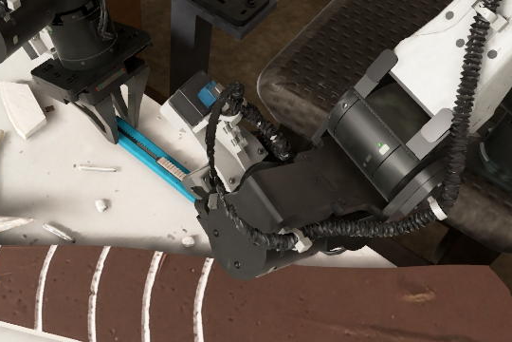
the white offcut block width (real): 32 mm
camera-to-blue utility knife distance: 571 mm
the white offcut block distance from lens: 597 mm
